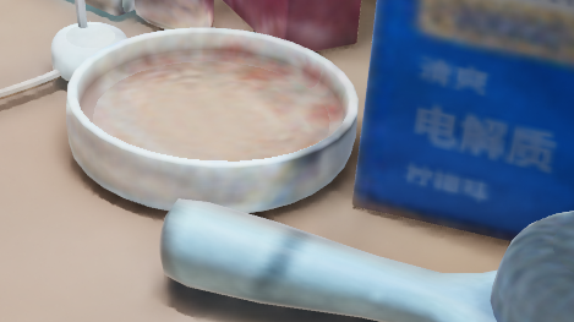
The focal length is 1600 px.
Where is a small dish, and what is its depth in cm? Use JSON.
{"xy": [268, 147], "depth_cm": 50.9}
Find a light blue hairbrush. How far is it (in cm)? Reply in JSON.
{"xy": [520, 301], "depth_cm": 41.0}
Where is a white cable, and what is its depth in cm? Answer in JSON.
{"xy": [72, 37], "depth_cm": 56.2}
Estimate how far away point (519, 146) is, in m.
0.467
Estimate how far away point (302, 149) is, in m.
0.491
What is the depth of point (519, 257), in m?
0.417
